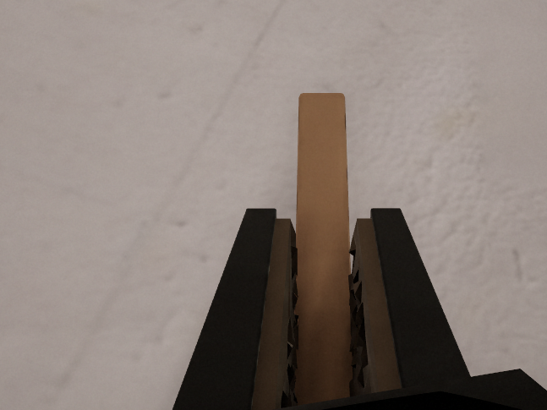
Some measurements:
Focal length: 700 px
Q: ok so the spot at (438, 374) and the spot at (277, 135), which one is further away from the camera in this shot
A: the spot at (277, 135)
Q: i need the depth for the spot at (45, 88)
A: 7.2 inches
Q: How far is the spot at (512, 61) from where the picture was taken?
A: 7.1 inches
